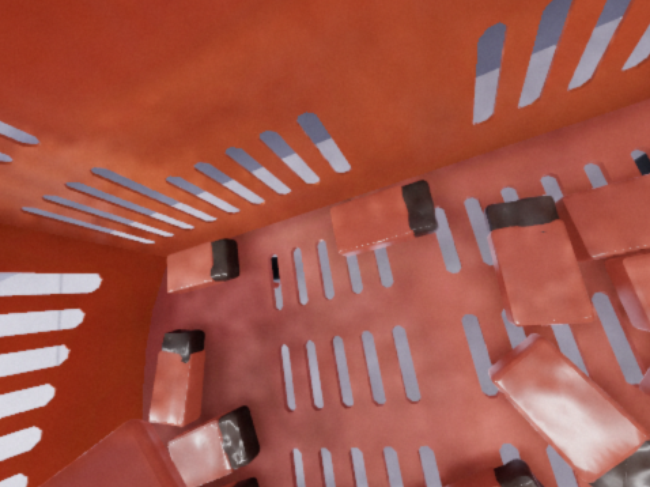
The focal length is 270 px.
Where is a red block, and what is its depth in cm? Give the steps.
Position in the image: (382, 221)
Opposite edges: (334, 231), (433, 205)
Size in pixels = sqrt((433 - 334)^2 + (231 - 205)^2) = 102 px
Real size: about 4.2 cm
Distance from the camera = focal length * real size / size in pixels = 270 * 4.2 / 102 = 11.1 cm
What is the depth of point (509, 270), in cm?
9.2
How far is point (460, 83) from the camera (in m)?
0.08
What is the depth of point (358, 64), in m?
0.07
